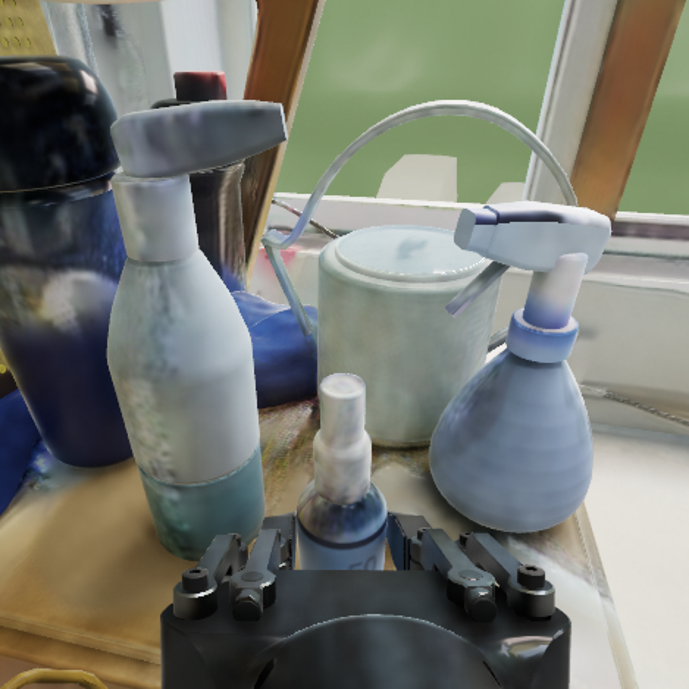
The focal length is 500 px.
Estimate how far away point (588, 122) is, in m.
0.797
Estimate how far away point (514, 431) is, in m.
0.260
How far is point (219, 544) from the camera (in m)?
0.142
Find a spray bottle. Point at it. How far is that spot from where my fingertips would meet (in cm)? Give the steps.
Where the fingertips would meet: at (340, 516), depth: about 23.1 cm
Spray bottle: at (516, 454), depth: about 26.1 cm
Ahead = object depth - fingertip depth = 26.1 - 23.1 = 3.0 cm
Right of the fingertips: about 9.3 cm
Down from the fingertips: about -2.4 cm
Distance = sqrt(ahead^2 + right^2 + down^2) = sqrt(3.0^2 + 9.3^2 + (-2.4)^2) = 10.1 cm
